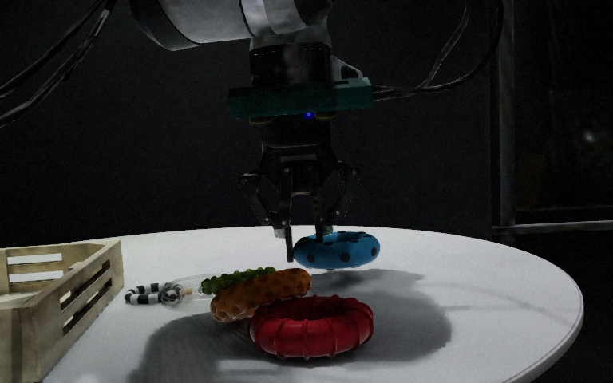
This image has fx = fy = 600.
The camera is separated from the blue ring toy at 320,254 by 62.0 cm.
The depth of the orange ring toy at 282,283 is 47.1 cm.
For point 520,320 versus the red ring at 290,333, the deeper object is point 520,320.
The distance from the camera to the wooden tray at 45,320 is 42.7 cm.
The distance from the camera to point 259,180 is 64.6 cm.
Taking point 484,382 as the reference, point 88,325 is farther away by 17.7 cm.
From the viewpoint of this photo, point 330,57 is 63.4 cm away.
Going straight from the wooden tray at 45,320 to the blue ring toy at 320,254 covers 28.0 cm.
